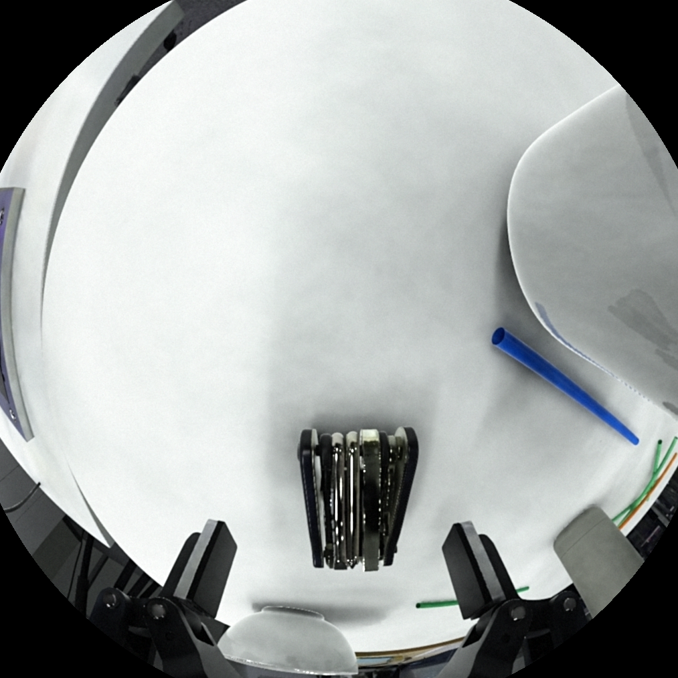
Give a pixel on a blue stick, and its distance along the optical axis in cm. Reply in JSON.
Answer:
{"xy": [546, 369], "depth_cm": 9.0}

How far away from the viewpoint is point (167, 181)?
0.078 m

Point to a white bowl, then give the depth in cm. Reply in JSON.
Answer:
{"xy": [287, 626], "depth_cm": 13.5}

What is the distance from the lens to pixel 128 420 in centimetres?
10.7

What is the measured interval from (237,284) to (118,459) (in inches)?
6.00

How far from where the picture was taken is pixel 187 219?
8.3cm

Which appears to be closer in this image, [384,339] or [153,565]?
[384,339]

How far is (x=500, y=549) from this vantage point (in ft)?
0.468

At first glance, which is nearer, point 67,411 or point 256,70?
point 256,70

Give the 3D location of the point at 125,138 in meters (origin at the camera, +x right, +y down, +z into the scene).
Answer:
(-0.106, -0.099, 0.069)

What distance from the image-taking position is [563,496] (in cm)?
12.8

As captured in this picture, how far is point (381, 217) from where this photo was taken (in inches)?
3.29

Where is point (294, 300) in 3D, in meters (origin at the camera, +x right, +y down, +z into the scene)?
(-0.016, -0.014, 0.091)

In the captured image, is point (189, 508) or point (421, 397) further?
point (189, 508)

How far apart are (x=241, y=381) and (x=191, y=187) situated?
0.269 feet

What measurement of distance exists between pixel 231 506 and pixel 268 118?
19.2 cm

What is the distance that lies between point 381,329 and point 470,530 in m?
0.084

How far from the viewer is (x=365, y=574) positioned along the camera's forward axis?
5.61 inches

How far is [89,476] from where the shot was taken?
0.127 metres
